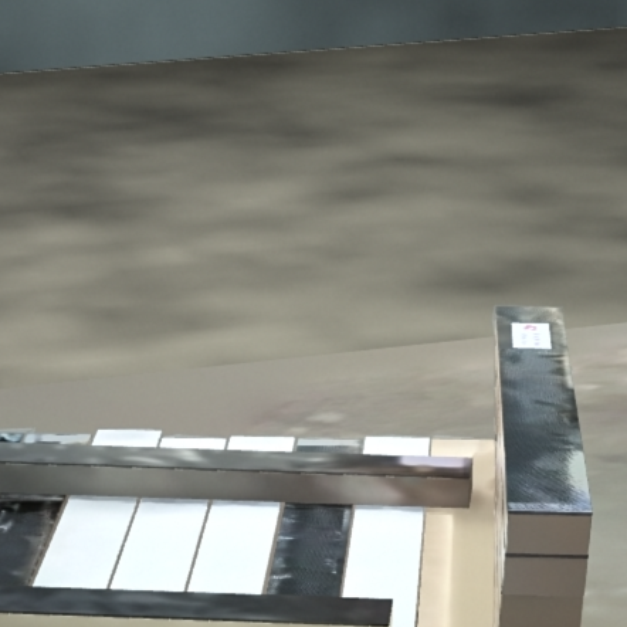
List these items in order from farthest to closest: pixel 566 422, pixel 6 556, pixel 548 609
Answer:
1. pixel 6 556
2. pixel 566 422
3. pixel 548 609

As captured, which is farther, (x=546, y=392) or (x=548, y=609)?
(x=546, y=392)

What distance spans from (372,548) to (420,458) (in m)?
0.110

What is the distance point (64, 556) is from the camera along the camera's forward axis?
5.349ft

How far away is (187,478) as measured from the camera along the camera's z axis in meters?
1.722

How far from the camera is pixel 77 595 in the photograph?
150.7 centimetres

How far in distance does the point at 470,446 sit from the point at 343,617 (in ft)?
1.227

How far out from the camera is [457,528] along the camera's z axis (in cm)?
167.8

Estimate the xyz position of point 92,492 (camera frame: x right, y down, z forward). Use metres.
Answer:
(-0.144, 0.117, 1.731)

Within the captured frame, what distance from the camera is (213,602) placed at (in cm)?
149.7

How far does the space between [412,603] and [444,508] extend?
0.161m

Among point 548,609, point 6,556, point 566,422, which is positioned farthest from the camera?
point 6,556

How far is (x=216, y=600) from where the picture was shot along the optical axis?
150.0 cm

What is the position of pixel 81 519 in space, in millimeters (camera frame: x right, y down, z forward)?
(-148, 131, 1692)

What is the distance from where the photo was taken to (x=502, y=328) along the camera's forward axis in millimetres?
1726

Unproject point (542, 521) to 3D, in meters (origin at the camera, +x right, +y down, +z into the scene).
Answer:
(0.118, 0.107, 1.364)

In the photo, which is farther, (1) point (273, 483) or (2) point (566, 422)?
(1) point (273, 483)

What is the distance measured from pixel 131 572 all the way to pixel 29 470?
156mm

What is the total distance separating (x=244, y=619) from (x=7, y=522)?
26.7cm

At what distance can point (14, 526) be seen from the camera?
5.510 ft

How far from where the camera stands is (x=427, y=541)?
5.436 ft

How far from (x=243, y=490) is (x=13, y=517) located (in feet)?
0.488
